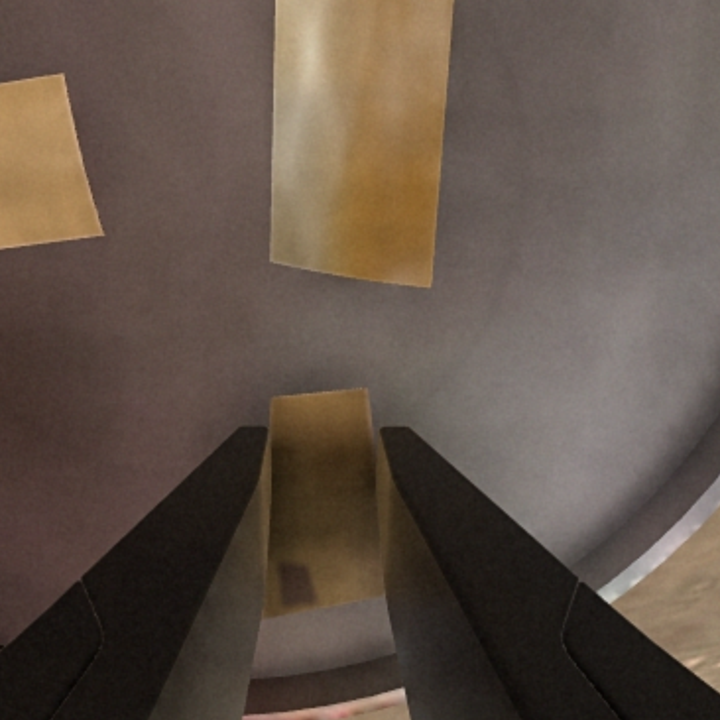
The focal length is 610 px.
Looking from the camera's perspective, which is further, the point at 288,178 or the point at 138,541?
the point at 288,178

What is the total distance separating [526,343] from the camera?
0.114 meters

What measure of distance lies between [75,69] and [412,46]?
0.054m

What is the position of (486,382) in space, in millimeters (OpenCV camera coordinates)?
(23, 3, 118)

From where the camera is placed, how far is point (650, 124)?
0.306 feet

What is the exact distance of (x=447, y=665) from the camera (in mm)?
56

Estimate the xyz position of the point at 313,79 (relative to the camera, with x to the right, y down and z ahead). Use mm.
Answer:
(-7, -45, 92)

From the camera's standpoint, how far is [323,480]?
88 millimetres

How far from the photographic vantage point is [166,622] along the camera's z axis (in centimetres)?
4.7

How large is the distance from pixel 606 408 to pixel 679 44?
60 millimetres

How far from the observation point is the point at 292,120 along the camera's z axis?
9.5 cm

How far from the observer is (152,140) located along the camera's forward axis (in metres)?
0.096

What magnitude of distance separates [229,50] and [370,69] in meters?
0.023

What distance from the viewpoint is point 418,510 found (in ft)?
0.207

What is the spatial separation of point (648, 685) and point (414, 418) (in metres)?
0.080

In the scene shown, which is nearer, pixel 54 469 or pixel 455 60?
pixel 455 60

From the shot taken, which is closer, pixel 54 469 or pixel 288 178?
pixel 288 178
